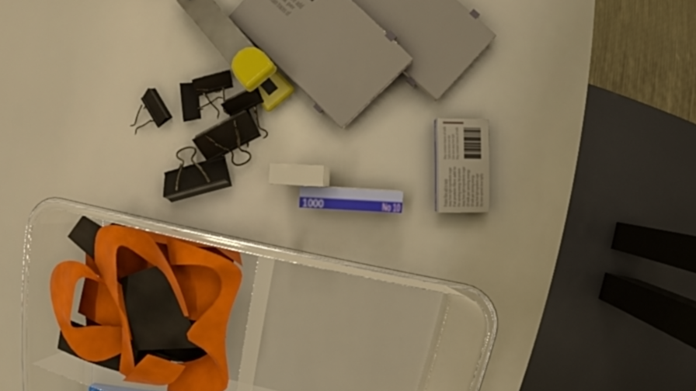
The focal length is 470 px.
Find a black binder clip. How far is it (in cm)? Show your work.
Position in the image: (179, 186)
Edges: (186, 146), (199, 194)
Size in pixels = √((199 − 186)² + (194 − 146)²) = 50 px
Real size ≈ 3.0 cm
Depth = focal length × real size / size in pixels = 470 × 3.0 / 50 = 28.2 cm
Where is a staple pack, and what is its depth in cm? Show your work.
Position in the image: (451, 174)
Edges: (461, 118), (461, 212)
Size in pixels = 212 − 118 = 94 px
Real size ≈ 5.3 cm
Depth = focal length × real size / size in pixels = 470 × 5.3 / 94 = 26.5 cm
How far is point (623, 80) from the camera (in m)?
0.956
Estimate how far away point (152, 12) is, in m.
0.266
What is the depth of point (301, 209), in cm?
27.4
